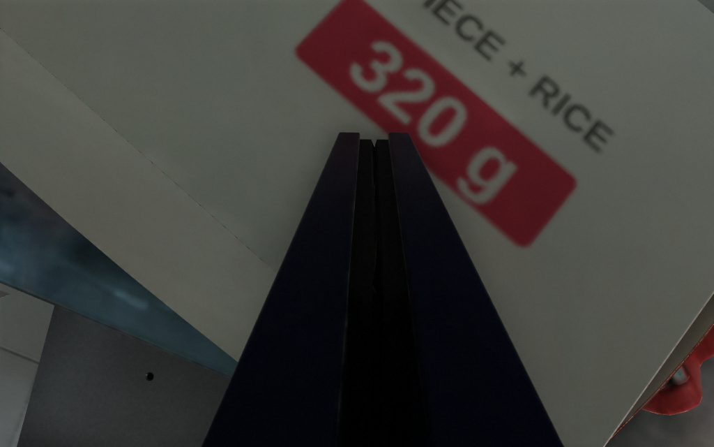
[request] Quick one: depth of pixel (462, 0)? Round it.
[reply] about 11 cm
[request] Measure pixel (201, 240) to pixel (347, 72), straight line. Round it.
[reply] about 4 cm
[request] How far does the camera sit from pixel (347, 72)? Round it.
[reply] about 10 cm
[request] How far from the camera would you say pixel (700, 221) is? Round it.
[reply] about 10 cm
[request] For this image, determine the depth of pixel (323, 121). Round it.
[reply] about 10 cm
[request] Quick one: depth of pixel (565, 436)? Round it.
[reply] about 9 cm
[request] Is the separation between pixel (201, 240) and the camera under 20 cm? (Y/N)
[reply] Y
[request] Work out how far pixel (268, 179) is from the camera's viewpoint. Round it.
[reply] about 10 cm
